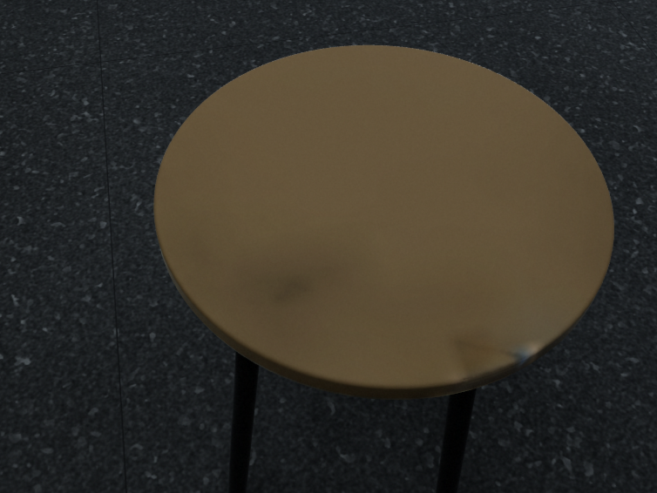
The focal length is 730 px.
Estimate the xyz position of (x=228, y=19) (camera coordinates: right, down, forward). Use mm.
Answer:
(-190, -433, 1400)

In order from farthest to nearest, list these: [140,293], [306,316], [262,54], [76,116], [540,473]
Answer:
[262,54] → [76,116] → [140,293] → [540,473] → [306,316]

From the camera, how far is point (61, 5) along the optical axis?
1.415 meters

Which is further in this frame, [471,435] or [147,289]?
[147,289]

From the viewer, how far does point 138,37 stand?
1.357 m

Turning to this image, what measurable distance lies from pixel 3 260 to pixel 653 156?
101.3cm

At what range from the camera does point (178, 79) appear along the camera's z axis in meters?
1.286

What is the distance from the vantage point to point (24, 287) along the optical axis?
100.5cm

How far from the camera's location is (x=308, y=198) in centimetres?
52.1

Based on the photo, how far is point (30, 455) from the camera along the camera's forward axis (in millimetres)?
858

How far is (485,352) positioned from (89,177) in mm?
850

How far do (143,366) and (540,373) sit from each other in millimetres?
508

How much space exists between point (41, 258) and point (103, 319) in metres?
0.146

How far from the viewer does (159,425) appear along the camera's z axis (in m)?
0.884

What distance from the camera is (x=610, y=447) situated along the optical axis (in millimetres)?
881

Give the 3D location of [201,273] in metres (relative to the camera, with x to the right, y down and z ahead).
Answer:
(-0.083, 0.017, 0.478)

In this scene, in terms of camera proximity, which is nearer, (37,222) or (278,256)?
(278,256)
